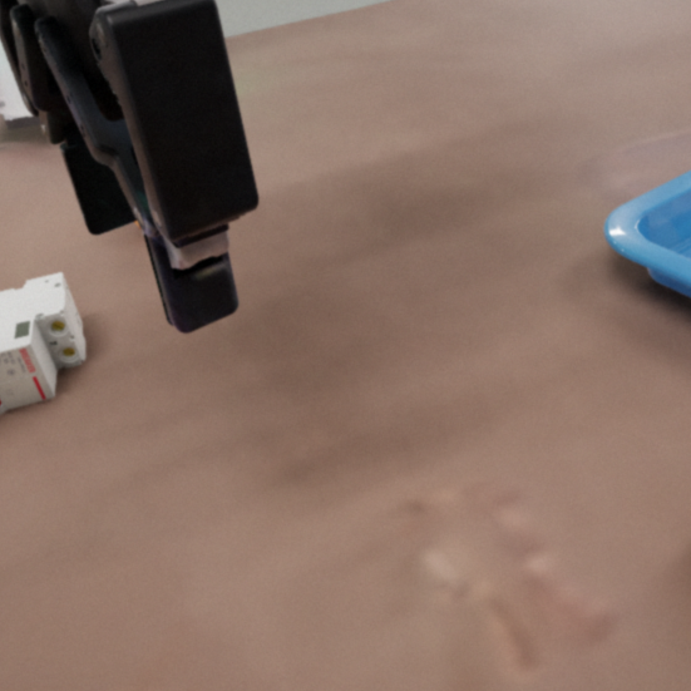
### Need to know if the point at (443, 113) is further from the camera than the point at (483, 334).
[1] No
[2] Yes
2

### Need to know if the point at (389, 479) is further from the camera than the point at (205, 623).
[1] No
[2] Yes
2

### How far off is the point at (526, 483) from whoever took this picture?
[1] 31.0 cm
[2] 16.4 cm
1

### Estimate the distance from the camera to the point at (603, 458).
[1] 3.5 cm
[2] 31.6 cm
[3] 7.3 cm
[4] 15.2 cm
2

